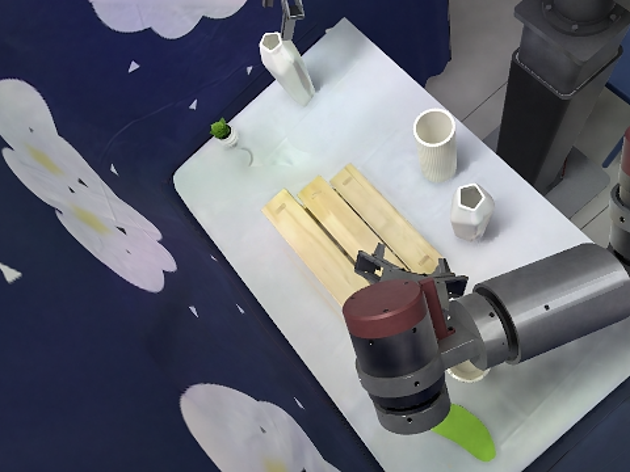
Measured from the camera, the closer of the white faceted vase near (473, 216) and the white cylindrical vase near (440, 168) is the white faceted vase.
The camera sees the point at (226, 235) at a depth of 45 inches.
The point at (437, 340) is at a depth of 15 inches.
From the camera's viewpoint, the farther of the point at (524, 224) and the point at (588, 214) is the point at (588, 214).
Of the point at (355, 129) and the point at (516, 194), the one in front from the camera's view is the point at (516, 194).
